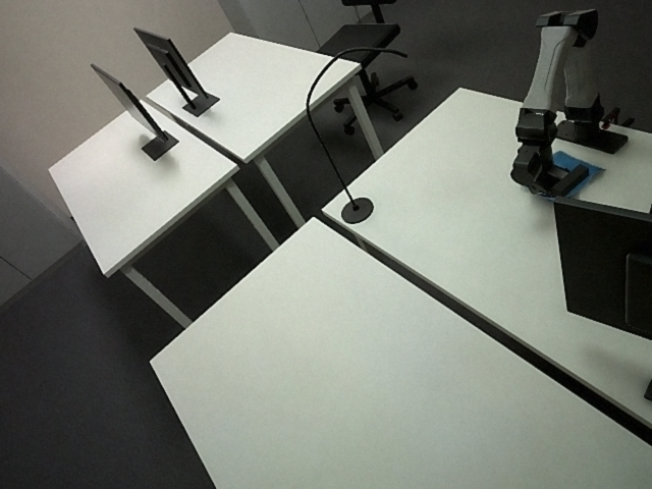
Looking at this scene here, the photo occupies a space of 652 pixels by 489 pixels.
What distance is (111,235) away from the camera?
215.9 cm

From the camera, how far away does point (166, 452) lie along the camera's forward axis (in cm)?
223.2

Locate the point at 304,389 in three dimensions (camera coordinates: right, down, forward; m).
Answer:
(-0.055, 0.367, 1.257)

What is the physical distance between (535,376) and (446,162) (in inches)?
30.35

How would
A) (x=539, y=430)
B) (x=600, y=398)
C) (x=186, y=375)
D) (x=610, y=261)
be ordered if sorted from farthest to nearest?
(x=600, y=398) → (x=186, y=375) → (x=539, y=430) → (x=610, y=261)

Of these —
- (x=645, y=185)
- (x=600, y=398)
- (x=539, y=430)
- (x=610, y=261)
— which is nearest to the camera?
(x=610, y=261)

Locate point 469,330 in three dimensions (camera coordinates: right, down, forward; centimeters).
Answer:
(34.0, 20.4, 117.8)

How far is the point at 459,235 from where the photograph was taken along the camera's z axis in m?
1.38

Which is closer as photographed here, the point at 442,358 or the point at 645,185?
the point at 442,358

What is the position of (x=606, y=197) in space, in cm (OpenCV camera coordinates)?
(71.5, -12.1, 126.5)

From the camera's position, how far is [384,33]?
9.675 ft

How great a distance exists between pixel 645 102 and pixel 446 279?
1863 millimetres

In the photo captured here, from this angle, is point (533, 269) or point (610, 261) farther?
point (533, 269)

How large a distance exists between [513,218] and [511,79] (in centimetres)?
197.0

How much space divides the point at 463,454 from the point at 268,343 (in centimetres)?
61.0

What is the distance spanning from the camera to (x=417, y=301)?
50.90 inches

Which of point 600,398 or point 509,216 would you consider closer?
point 509,216

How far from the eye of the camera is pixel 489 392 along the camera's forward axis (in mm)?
1064

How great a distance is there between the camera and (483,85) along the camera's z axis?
3.06 meters

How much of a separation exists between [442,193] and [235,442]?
35.95 inches

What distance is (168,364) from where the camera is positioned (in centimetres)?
151.0

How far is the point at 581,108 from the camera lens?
131.0 cm

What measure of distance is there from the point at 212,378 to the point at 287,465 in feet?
1.22
